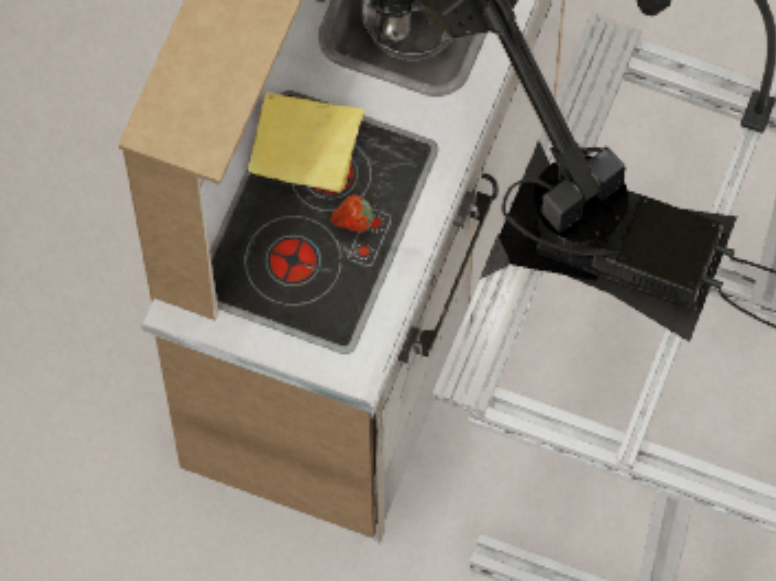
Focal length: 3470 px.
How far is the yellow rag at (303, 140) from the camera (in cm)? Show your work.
Actual size ≈ 10.8 cm
Opposite edges: (257, 130), (351, 151)
Size in the image = sqrt((351 - 257)^2 + (151 - 130)^2) = 96 px
Distance = focal length * actual size / size in the image = 3470 * 10.8 / 96 = 390.4 cm
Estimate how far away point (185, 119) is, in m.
3.467
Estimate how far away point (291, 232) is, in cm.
387.8
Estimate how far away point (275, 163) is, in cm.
390.2
